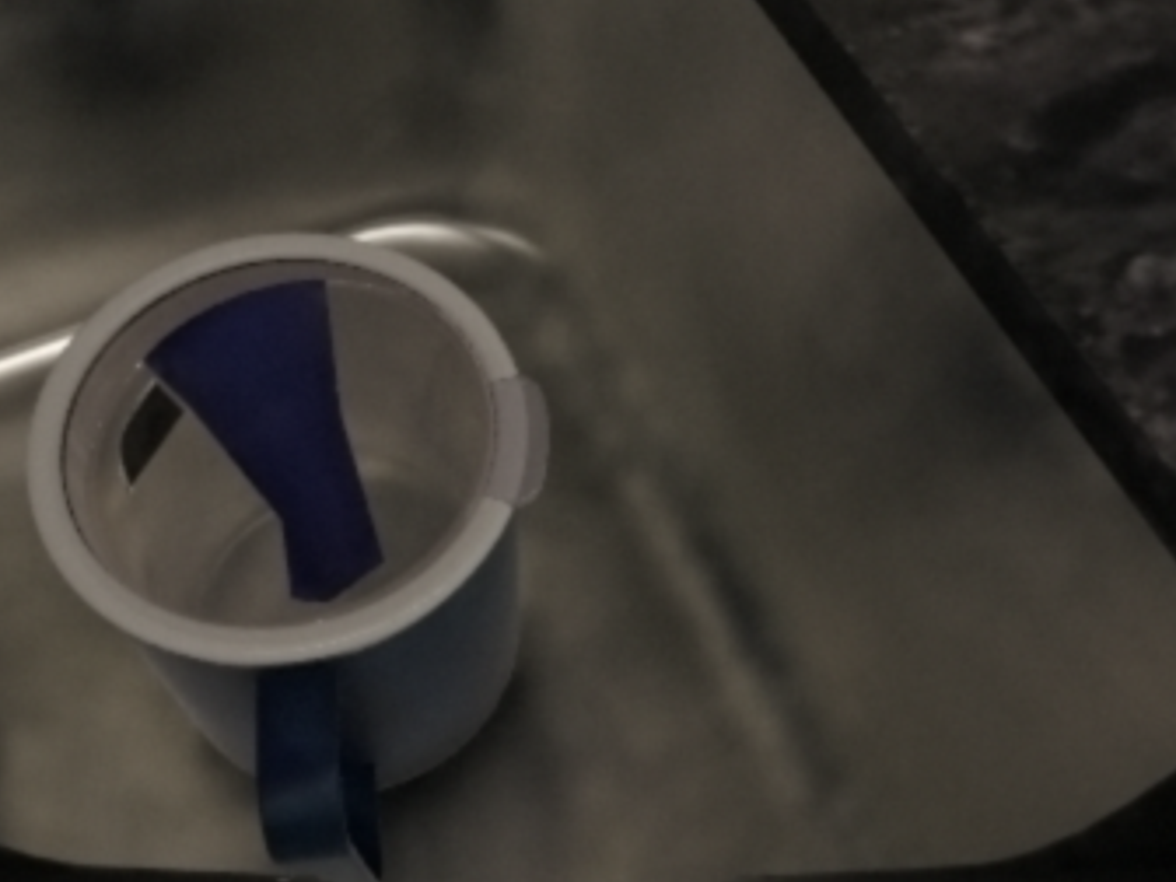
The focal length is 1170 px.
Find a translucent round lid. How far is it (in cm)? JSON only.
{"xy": [267, 414], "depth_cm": 22.4}
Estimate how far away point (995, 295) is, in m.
0.188
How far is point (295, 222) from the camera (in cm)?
34.7
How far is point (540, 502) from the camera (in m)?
0.328
